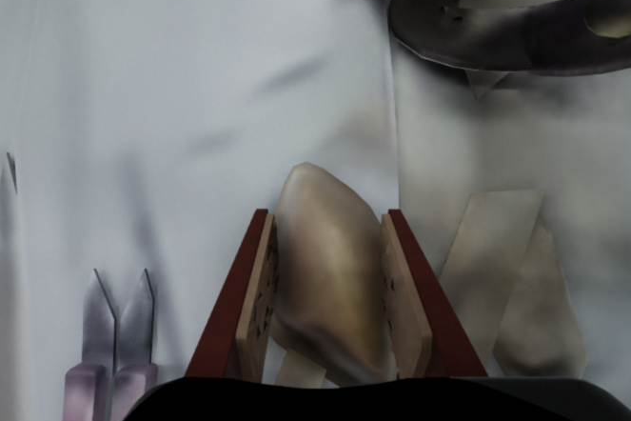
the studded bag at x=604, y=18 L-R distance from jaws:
6.7 cm to the right
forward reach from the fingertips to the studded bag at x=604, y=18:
1.1 cm
